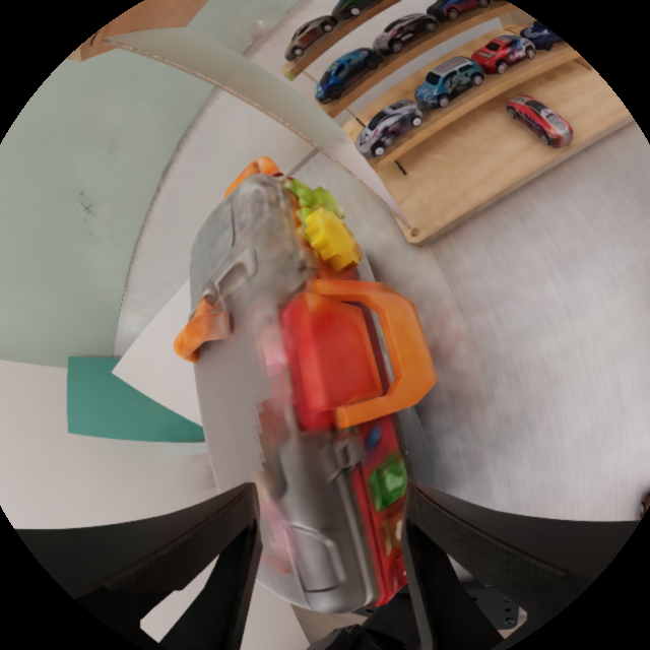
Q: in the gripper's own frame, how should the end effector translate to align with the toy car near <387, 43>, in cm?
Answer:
right 4.8 cm, then up 27.5 cm
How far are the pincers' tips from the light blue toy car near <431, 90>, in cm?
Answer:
24.9 cm
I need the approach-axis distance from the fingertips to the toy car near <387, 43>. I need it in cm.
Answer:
5.3 cm
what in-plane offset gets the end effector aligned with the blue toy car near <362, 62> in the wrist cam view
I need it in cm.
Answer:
right 2.8 cm, then up 26.0 cm
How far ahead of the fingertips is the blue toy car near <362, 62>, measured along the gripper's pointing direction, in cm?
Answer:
6.9 cm
